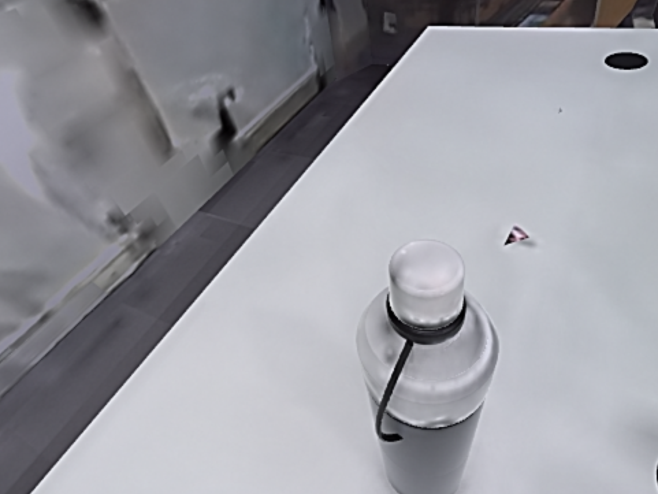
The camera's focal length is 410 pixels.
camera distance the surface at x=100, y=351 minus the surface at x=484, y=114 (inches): 27.6
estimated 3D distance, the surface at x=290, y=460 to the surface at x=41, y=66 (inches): 51.6
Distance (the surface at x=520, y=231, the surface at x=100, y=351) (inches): 54.2
